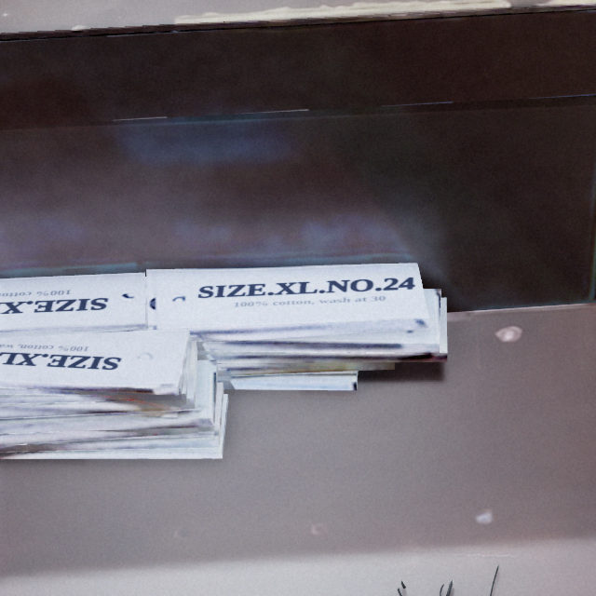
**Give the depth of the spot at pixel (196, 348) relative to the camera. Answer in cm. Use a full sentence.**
In this image, the depth of the spot at pixel (196, 348) is roughly 73.2cm.

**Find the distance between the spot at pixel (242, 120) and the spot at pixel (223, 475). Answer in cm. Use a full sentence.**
The direct distance between the spot at pixel (242, 120) and the spot at pixel (223, 475) works out to 14.4cm.

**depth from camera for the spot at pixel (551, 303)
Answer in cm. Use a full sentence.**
From the lens, the spot at pixel (551, 303) is about 76.7cm away.

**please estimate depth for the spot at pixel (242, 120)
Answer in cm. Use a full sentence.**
The spot at pixel (242, 120) sits 69.1cm from the camera.

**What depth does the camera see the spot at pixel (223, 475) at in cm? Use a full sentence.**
The image puts the spot at pixel (223, 475) at a depth of 71.5cm.

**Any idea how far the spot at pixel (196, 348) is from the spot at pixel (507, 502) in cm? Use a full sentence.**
The estimated distance from the spot at pixel (507, 502) to the spot at pixel (196, 348) is 14.4cm.

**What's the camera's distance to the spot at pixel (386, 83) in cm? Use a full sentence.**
Measured from the camera, the spot at pixel (386, 83) is 67.9cm away.

